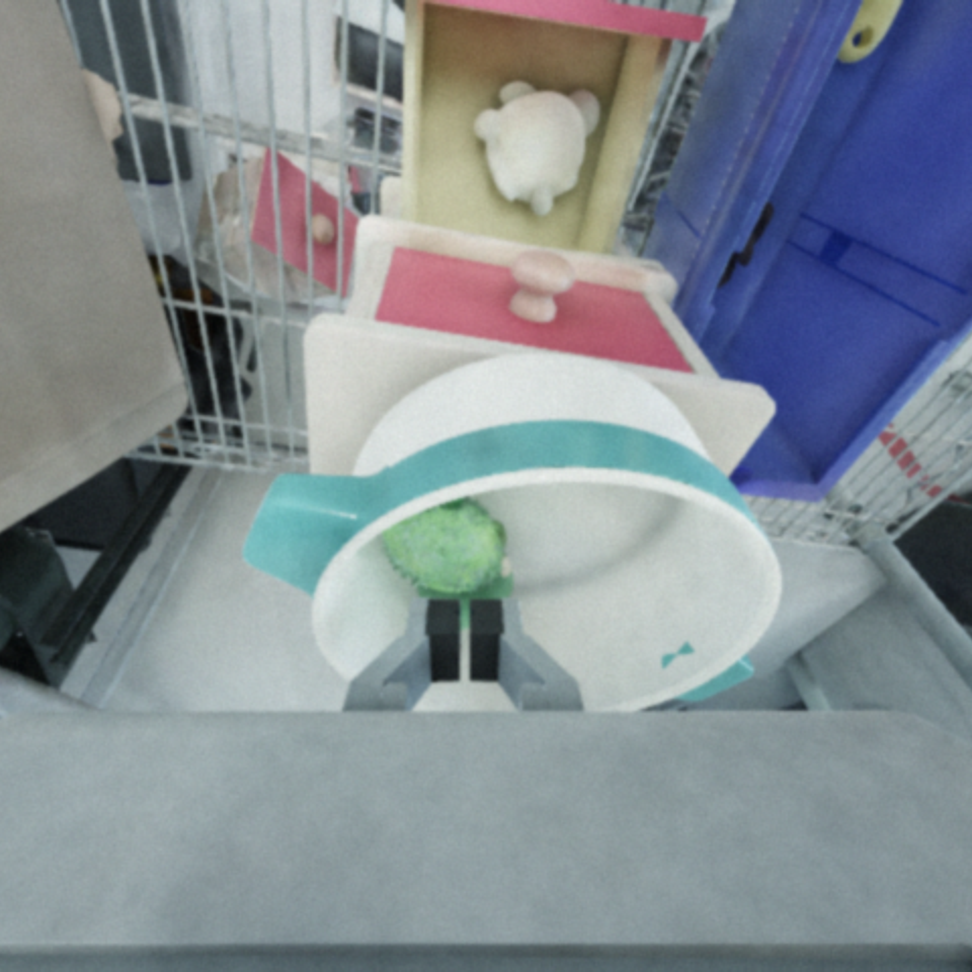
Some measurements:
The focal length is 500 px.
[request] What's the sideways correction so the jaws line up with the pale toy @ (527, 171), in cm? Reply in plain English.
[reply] To line the gripper up with the pale toy @ (527, 171), it needs to move 3.3 centimetres to the right.
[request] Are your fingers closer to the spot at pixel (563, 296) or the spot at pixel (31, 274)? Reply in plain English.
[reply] Weighing the spot at pixel (563, 296) against the spot at pixel (31, 274), the one closer to the hand is the spot at pixel (563, 296).
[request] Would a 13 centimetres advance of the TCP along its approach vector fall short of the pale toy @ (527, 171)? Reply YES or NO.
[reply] YES
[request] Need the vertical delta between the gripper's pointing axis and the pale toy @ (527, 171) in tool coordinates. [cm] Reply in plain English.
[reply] To line the gripper up with the pale toy @ (527, 171) in its own frame, it must move 13.5 centimetres up.
